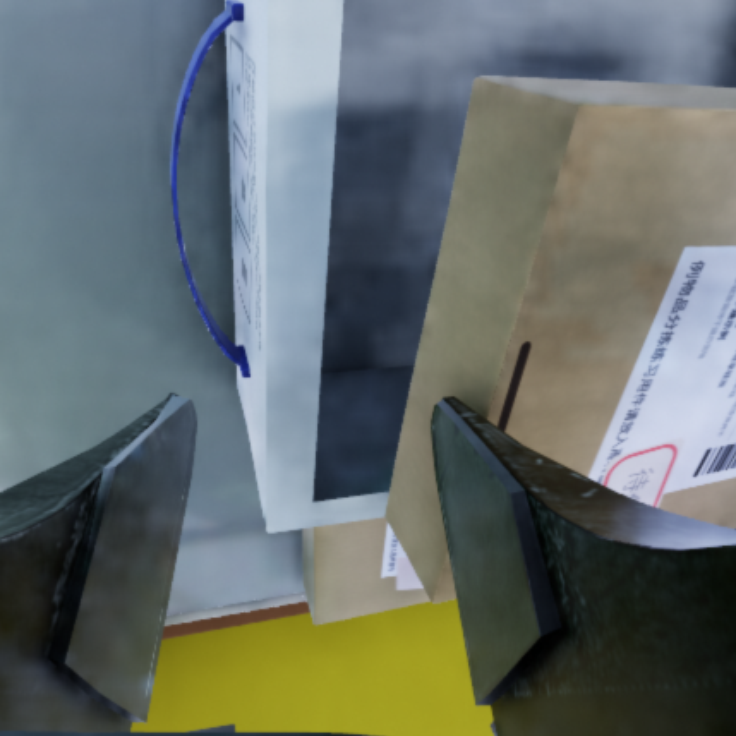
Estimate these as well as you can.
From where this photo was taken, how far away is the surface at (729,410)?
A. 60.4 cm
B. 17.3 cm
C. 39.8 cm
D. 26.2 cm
B. 17.3 cm
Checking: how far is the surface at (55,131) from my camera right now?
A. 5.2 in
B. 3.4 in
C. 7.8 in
C. 7.8 in
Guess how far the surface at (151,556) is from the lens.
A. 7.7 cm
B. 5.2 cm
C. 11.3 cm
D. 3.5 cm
C. 11.3 cm
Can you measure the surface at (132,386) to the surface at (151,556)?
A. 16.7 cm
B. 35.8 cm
A. 16.7 cm
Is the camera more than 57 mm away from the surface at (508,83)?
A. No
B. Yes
B. Yes
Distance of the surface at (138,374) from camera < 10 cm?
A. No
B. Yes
A. No
